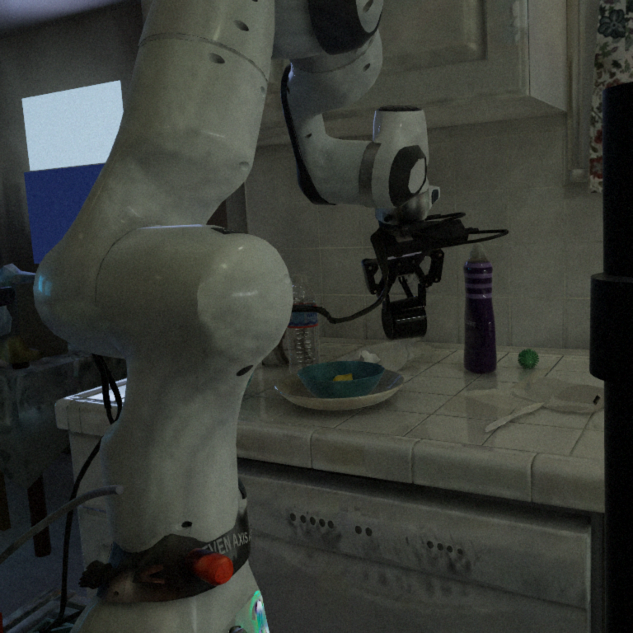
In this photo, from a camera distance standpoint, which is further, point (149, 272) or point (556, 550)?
point (556, 550)

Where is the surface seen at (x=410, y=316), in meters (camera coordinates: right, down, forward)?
(0.163, -0.001, 1.231)

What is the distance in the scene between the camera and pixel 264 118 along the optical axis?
133.5 centimetres

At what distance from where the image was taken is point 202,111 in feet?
1.77

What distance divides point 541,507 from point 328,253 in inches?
28.75

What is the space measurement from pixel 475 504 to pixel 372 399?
235 mm

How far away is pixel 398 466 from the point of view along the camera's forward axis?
0.95 m

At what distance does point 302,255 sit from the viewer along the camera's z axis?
1.71m

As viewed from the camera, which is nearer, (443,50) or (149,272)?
(149,272)

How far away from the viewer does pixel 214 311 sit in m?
0.47

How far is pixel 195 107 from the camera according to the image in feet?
1.76

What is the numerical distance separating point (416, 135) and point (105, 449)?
0.70m

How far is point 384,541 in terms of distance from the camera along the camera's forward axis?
0.97m

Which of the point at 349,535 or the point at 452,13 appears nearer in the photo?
the point at 349,535

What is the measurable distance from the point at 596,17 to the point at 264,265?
110.0 centimetres

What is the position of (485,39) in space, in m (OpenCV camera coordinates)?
(0.267, -0.438, 1.118)

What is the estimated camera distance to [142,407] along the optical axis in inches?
20.37
